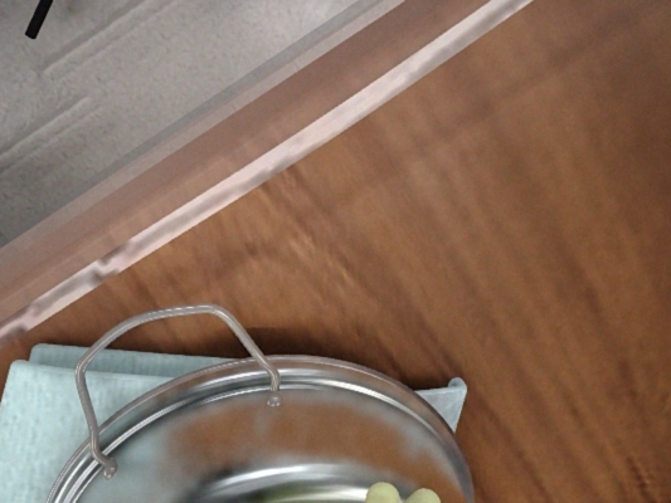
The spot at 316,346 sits 7.5 in from the camera.
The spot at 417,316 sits 7.5 in from the camera.
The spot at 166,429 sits 6.6 in from the camera.
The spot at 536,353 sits 7.9 in from the camera.
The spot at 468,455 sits 8.3 in from the camera.
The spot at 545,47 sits 6.6 in from the camera.
